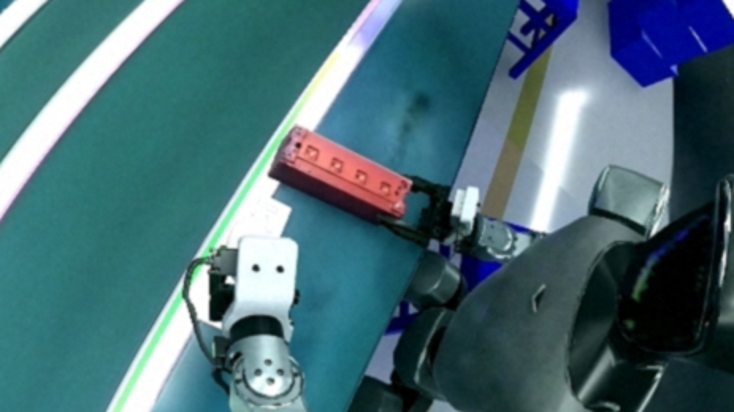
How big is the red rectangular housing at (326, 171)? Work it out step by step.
Actual size ≈ 18.6 cm
Opposite edges: (277, 147), (405, 211)
Size in the image = √((405 - 277)² + (211 - 147)²) = 143 px
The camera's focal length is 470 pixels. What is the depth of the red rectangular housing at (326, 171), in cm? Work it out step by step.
Depth = focal length · actual size / size in the image = 470 · 18.6 / 143 = 61.1 cm
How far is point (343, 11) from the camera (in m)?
0.75
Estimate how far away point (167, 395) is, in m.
0.47
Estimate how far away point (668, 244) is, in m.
0.26
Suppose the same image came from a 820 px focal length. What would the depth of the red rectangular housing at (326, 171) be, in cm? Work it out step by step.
Depth = focal length · actual size / size in the image = 820 · 18.6 / 143 = 106.7 cm
